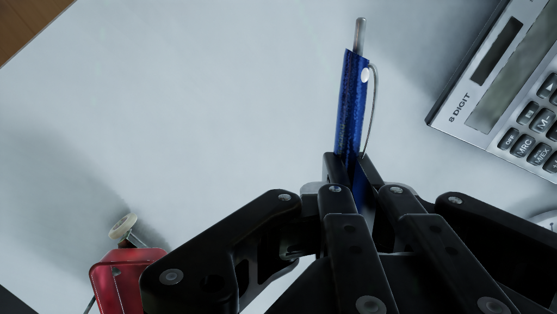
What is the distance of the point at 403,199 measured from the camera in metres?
0.120

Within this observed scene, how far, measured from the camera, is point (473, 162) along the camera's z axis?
246 millimetres

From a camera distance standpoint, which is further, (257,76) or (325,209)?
(257,76)

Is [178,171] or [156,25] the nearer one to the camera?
[156,25]

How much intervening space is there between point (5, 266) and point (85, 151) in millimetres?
122

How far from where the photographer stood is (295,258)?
0.125 meters

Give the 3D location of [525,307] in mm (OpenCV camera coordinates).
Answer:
(56, 34, 82)

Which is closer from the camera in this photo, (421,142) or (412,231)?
(412,231)

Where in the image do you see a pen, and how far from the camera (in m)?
(360,72), 0.141 m

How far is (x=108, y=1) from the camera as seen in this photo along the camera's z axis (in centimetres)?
20.2

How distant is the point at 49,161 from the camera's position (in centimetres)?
23.9

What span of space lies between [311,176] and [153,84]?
0.118 metres

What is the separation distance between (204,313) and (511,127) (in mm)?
218

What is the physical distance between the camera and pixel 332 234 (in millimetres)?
95

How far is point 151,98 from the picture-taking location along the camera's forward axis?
8.81 inches

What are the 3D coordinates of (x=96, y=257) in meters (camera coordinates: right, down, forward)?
(-0.137, 0.075, 0.270)

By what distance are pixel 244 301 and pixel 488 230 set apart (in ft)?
0.255

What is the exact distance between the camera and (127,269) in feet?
0.804
